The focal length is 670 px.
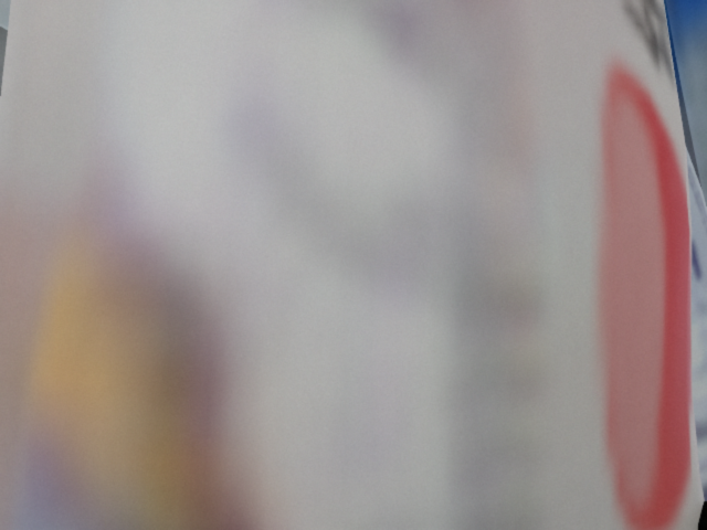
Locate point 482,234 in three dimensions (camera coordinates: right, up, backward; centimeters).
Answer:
(1.2, 0.3, -6.2)

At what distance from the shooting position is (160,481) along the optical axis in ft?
0.187

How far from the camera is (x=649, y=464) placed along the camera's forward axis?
75mm

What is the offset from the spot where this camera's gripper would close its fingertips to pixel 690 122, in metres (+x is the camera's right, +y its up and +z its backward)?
(0.104, 0.080, -0.103)

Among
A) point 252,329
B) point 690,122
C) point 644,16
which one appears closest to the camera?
point 252,329

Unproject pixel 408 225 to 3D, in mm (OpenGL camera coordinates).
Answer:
(5, 3, -59)

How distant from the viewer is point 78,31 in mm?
61

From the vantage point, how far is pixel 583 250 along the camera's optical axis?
0.068 meters

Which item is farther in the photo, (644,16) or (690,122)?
(690,122)

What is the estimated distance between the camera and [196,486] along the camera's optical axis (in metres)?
0.056

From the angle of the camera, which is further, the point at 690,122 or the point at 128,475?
the point at 690,122

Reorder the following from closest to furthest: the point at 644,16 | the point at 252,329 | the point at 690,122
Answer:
the point at 252,329, the point at 644,16, the point at 690,122

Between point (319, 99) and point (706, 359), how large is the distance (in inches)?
5.62

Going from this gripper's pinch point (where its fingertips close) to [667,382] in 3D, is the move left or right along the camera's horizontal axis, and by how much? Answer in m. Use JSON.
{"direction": "right", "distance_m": 0.036}

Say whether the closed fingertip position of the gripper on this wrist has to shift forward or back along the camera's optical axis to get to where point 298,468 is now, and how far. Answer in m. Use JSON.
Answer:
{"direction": "back", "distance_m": 0.051}

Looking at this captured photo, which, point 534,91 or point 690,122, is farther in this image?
point 690,122

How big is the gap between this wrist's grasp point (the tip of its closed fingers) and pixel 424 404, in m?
0.054

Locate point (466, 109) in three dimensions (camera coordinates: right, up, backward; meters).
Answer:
(0.010, 0.014, -0.062)

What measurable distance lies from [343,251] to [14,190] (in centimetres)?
3.3

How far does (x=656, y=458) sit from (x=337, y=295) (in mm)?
44

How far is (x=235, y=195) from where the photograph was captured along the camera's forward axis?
0.184 feet

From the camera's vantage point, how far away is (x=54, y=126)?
62mm

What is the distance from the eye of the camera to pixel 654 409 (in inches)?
2.99

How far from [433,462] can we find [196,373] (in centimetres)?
2.2

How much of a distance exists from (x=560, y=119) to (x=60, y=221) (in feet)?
0.160

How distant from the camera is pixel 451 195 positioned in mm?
61
